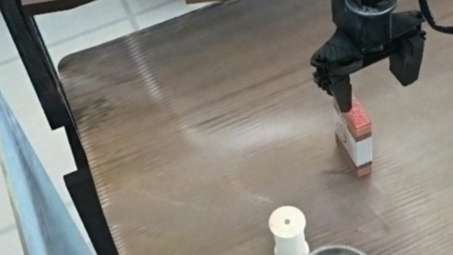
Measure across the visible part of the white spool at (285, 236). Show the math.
Real span: about 2.5 cm
Edges: (274, 238), (303, 234)
Span in pixels = sqrt((303 - 274)^2 + (238 - 234)^2) = 29 px
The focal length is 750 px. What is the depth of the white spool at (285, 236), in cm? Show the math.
Depth = focal length * real span / span in pixels = 750 * 2.5 / 29 = 64.7 cm
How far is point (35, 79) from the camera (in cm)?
82.6
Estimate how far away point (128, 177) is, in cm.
73.1
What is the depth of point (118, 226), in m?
0.69
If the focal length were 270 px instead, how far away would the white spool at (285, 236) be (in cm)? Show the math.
Depth = focal length * real span / span in pixels = 270 * 2.5 / 29 = 23.3 cm
